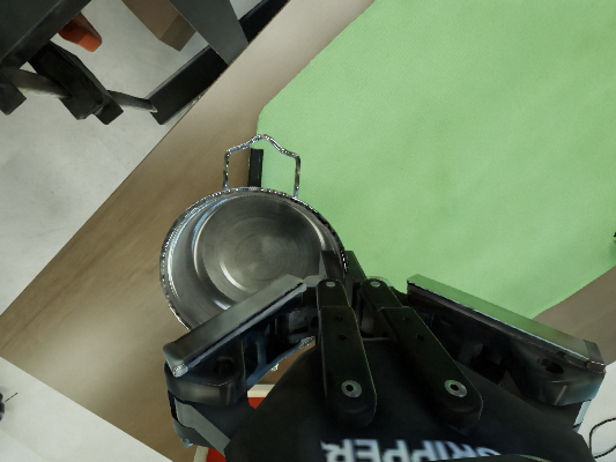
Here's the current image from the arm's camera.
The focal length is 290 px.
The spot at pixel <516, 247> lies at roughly 26 cm from the camera.
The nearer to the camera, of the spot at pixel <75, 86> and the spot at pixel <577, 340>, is the spot at pixel <577, 340>.
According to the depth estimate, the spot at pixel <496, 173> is 23 cm from the camera.
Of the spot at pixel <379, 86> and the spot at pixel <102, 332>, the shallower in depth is the spot at pixel <379, 86>.
